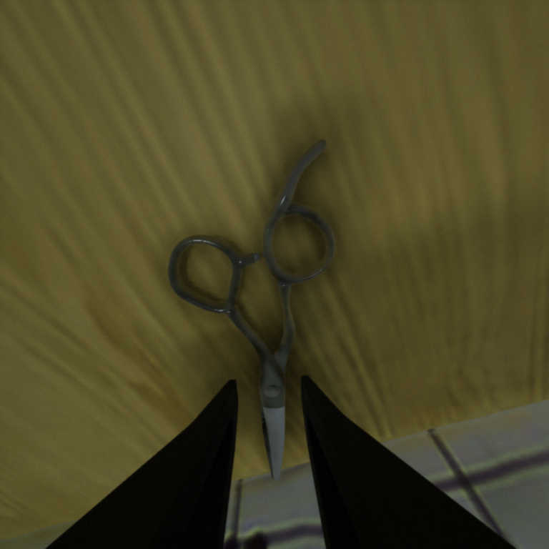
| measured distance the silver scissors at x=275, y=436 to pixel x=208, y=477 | 1.7 inches. |
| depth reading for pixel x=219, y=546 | 2.6 inches. |
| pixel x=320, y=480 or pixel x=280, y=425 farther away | Pixel x=280, y=425. |
